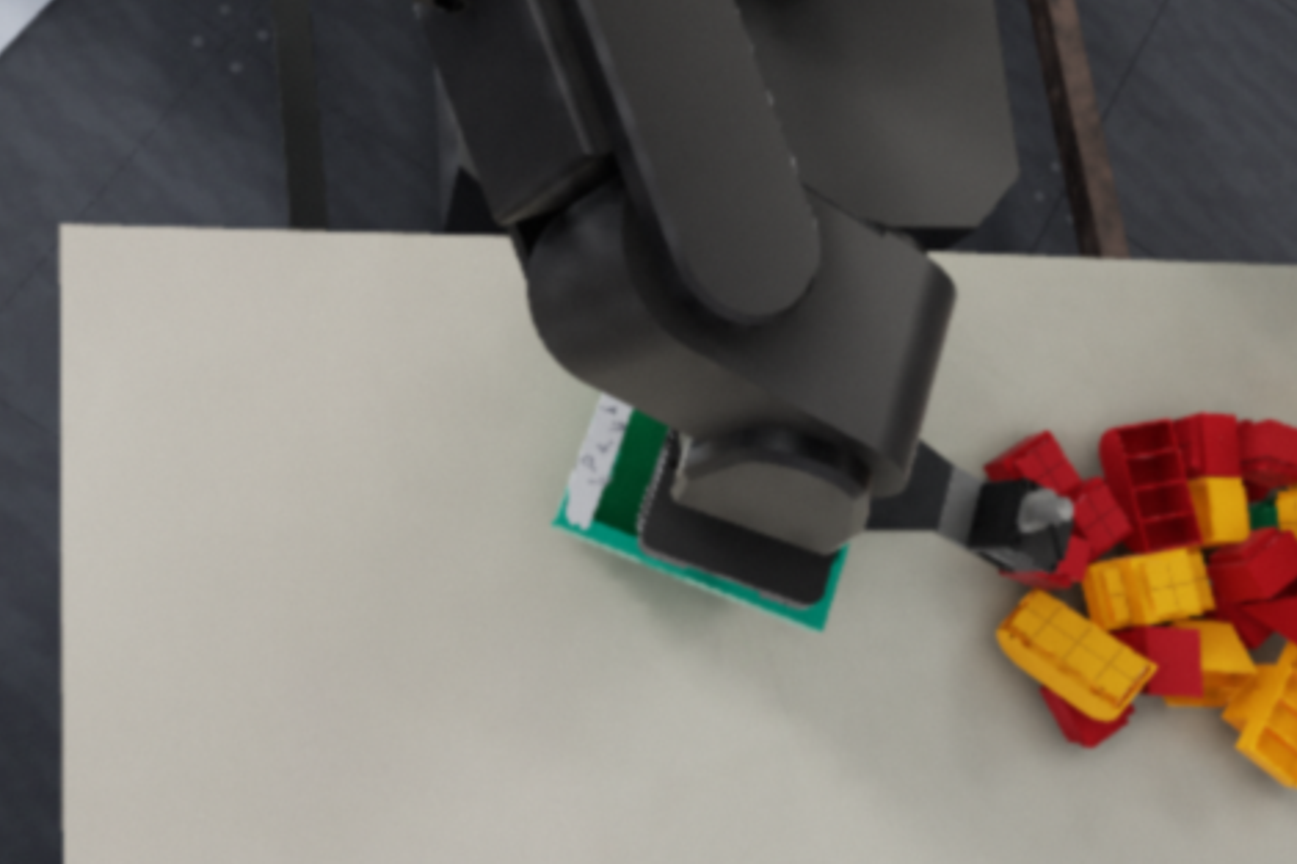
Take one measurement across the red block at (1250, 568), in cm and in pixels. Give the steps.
Physical size ~ 4.4 cm
Edge pixels: (1220, 591), (1296, 536)
Size in pixels = sqrt((1296 - 1220)**2 + (591 - 536)**2) = 94 px
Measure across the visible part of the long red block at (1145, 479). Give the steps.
Physical size ~ 6.4 cm
Edge pixels: (1131, 425), (1164, 549)
Size in pixels = sqrt((1164 - 1131)**2 + (549 - 425)**2) = 128 px
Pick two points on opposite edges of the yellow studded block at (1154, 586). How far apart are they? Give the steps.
Physical size ~ 6.4 cm
Edge pixels: (1087, 599), (1208, 577)
Size in pixels = sqrt((1208 - 1087)**2 + (599 - 577)**2) = 123 px
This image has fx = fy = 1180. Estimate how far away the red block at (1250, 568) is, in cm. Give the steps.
Distance = focal length * physical size / size in pixels = 1180 * 4.4 / 94 = 55.2 cm
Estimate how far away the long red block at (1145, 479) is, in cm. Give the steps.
Distance = focal length * physical size / size in pixels = 1180 * 6.4 / 128 = 59.0 cm
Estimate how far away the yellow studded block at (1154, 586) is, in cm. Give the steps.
Distance = focal length * physical size / size in pixels = 1180 * 6.4 / 123 = 61.4 cm
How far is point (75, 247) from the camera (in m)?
0.52
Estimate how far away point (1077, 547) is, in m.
0.56
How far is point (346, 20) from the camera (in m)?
1.40
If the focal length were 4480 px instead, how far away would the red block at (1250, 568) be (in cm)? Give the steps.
Distance = focal length * physical size / size in pixels = 4480 * 4.4 / 94 = 209.7 cm
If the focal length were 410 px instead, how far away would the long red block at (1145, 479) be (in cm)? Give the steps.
Distance = focal length * physical size / size in pixels = 410 * 6.4 / 128 = 20.5 cm
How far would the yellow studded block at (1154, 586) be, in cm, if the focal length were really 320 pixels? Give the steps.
Distance = focal length * physical size / size in pixels = 320 * 6.4 / 123 = 16.7 cm
